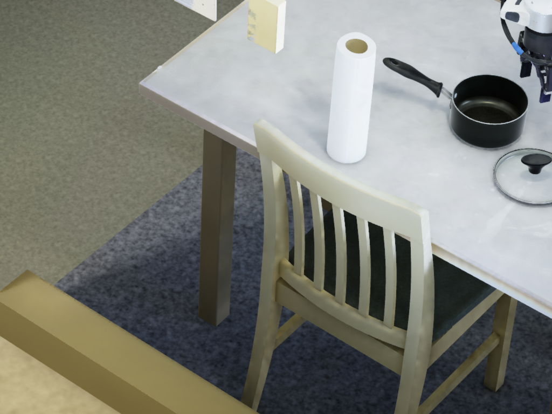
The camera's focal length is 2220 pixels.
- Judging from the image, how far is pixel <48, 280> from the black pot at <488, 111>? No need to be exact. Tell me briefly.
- Best guess: 4 feet.
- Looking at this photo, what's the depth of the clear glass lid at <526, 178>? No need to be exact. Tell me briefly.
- It's 15 feet away.
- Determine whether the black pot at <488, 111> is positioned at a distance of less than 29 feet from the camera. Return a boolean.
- true
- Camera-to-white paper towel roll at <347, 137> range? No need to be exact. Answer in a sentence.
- The camera is 15 feet from the white paper towel roll at <347, 137>.
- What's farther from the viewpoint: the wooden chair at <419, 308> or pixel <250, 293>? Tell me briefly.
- My answer is pixel <250, 293>.
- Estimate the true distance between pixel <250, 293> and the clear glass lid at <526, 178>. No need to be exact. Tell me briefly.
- About 3 feet, straight-line.
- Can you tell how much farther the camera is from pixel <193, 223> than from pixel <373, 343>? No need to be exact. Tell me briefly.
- Roughly 3 feet.
